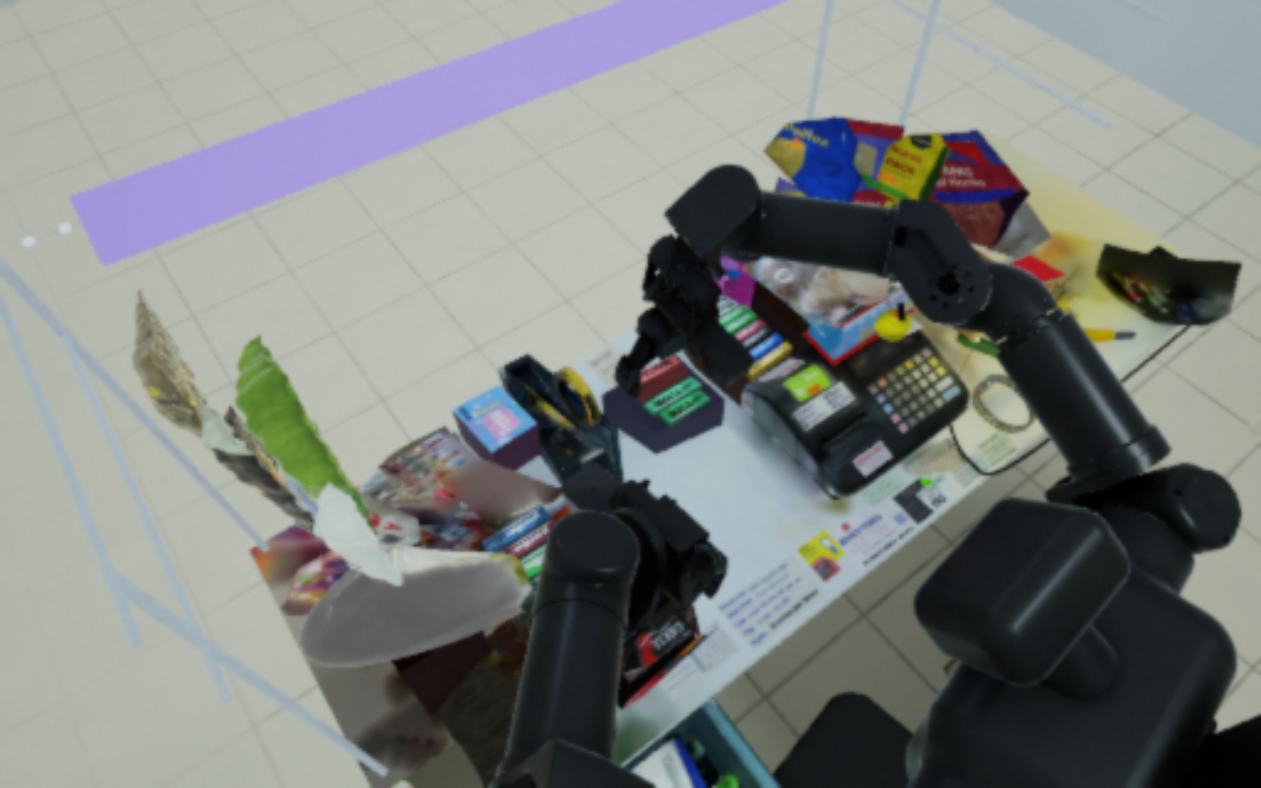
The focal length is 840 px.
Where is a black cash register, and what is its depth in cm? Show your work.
Pixel: (801, 414)
Endpoints: (784, 453), (932, 342)
Span in the image = sqrt((932 - 784)**2 + (453 - 342)**2) = 185 px
Actual span ~ 27.8 cm
Distance from the camera = focal length * actual span / span in the image = 840 * 27.8 / 185 = 126.2 cm
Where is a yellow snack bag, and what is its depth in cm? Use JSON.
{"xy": [905, 156], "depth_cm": 105.9}
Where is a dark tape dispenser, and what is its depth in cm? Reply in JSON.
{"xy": [562, 405], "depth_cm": 122.6}
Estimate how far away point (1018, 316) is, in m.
0.86
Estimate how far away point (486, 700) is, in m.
0.99
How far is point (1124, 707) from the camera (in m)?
0.67
